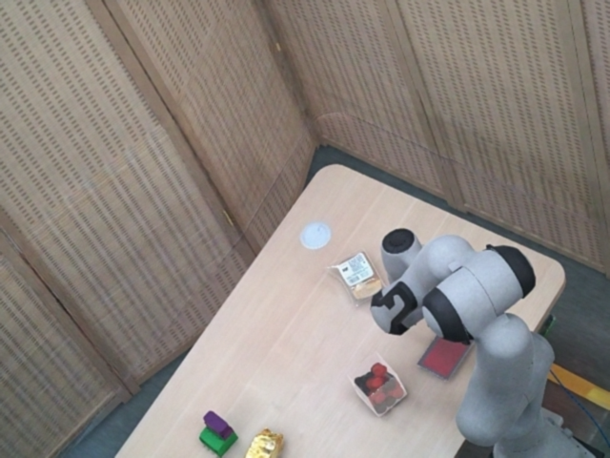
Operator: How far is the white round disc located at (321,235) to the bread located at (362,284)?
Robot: 0.21 m
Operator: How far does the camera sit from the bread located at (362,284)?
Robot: 3.77 m
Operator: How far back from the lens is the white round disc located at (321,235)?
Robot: 3.92 m
